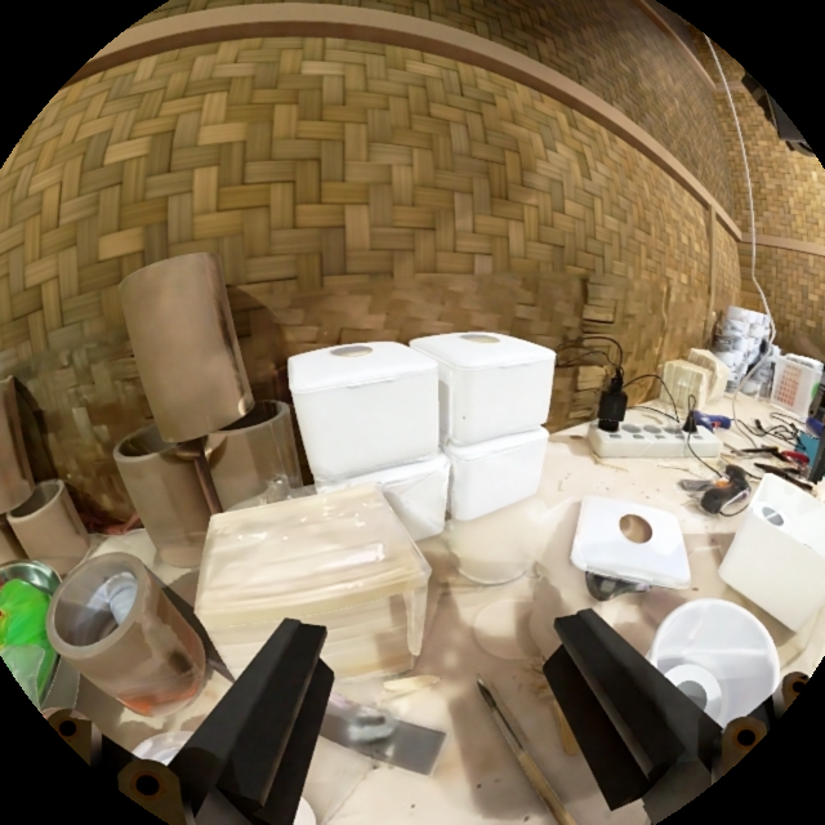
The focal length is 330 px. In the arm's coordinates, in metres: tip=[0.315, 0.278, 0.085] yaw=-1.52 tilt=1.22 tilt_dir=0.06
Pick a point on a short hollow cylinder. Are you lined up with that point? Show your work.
Short hollow cylinder: at (160, 638)
Where the gripper would land if it went straight down: (431, 734)
Offset right in the picture ~ -0.158 m
Offset up in the picture ~ 0.015 m
Picture right, in the arm's axes = (cos(yaw), sin(yaw)) = (cos(-1.52), sin(-1.52)) = (0.051, -0.999)
Picture up, in the arm's axes = (-sin(yaw), cos(yaw)) = (0.999, 0.051)
Move = offset right * picture right + offset up * picture up = -0.158 * (0.051, -0.999) + 0.015 * (0.999, 0.051) = (0.007, 0.159) m
Goal = tip + move = (0.315, 0.278) + (0.007, 0.159) = (0.322, 0.437) m
Distance to move = sqrt(0.007**2 + 0.159**2) = 0.159 m
Lined up (within 0.02 m)? 0.159 >= 0.02, so no
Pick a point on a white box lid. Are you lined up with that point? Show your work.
White box lid: at (601, 514)
Where the gripper would land if it went straight down: (431, 734)
Offset right in the picture ~ 0.179 m
Offset up in the picture ~ 0.175 m
Picture right, in the arm's axes = (cos(yaw), sin(yaw)) = (cos(-1.52), sin(-1.52)) = (0.051, -0.999)
Picture up, in the arm's axes = (-sin(yaw), cos(yaw)) = (0.999, 0.051)
Move = offset right * picture right + offset up * picture up = 0.179 * (0.051, -0.999) + 0.175 * (0.999, 0.051) = (0.184, -0.170) m
Goal = tip + move = (0.315, 0.278) + (0.184, -0.170) = (0.499, 0.108) m
Distance to move = sqrt(0.184**2 + (-0.170)**2) = 0.251 m
Lined up (within 0.02 m)? 0.251 >= 0.02, so no
